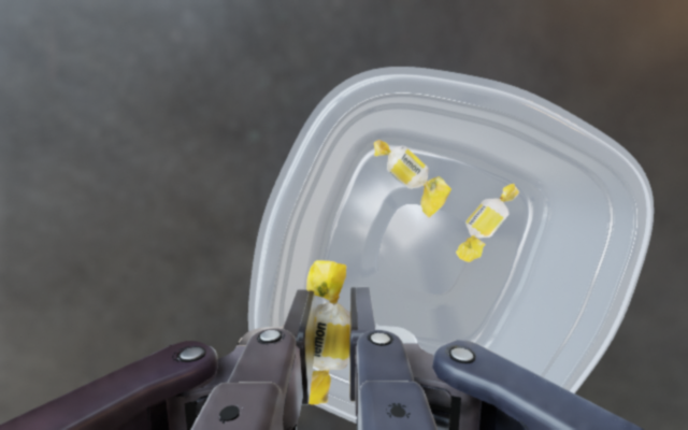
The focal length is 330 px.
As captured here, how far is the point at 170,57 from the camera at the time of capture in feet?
0.615

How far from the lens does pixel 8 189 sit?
19.9 centimetres

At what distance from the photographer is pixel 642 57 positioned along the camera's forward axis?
0.619ft

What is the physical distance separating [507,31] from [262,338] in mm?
203

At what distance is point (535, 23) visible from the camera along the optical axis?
18.5 centimetres

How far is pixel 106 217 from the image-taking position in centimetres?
20.2

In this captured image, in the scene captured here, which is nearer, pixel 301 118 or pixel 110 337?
pixel 301 118

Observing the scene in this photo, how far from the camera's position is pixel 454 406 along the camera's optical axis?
74 mm

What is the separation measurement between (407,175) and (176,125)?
13.7cm

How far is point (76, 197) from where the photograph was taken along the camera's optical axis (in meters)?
0.200

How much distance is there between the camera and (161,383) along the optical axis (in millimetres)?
68

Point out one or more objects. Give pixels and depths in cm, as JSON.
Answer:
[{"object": "sweet", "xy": [487, 218], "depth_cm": 19.0}]

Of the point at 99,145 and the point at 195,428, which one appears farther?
the point at 99,145

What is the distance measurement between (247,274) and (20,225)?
0.460 ft

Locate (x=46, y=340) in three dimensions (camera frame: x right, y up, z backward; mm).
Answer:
(-192, -81, -215)

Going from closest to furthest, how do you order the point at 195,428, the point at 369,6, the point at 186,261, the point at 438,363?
the point at 195,428 → the point at 438,363 → the point at 369,6 → the point at 186,261

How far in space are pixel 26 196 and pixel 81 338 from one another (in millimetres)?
94

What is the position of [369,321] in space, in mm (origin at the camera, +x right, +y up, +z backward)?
(7, -32, -98)
